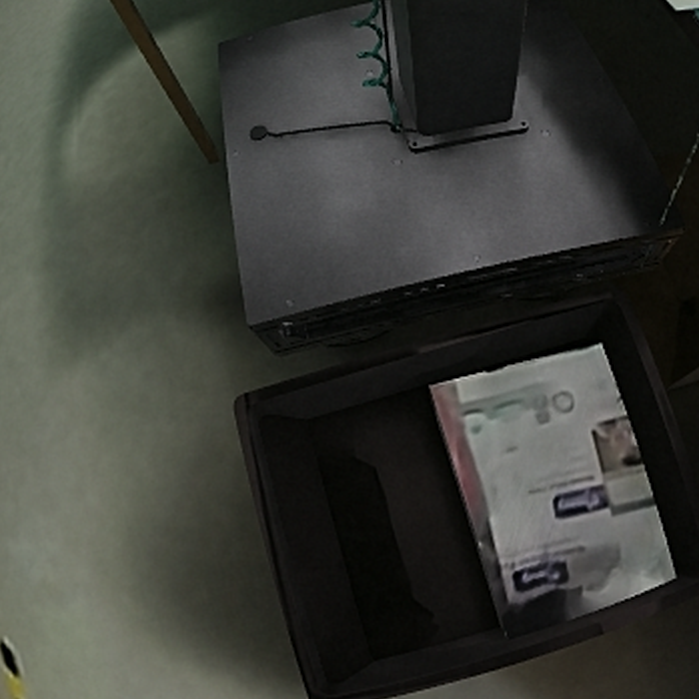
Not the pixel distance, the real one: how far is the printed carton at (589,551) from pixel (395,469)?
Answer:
286 millimetres.
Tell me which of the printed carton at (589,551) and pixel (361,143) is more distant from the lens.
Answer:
Pixel (361,143).
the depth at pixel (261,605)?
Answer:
1002 millimetres.
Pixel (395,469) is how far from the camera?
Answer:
767 millimetres.
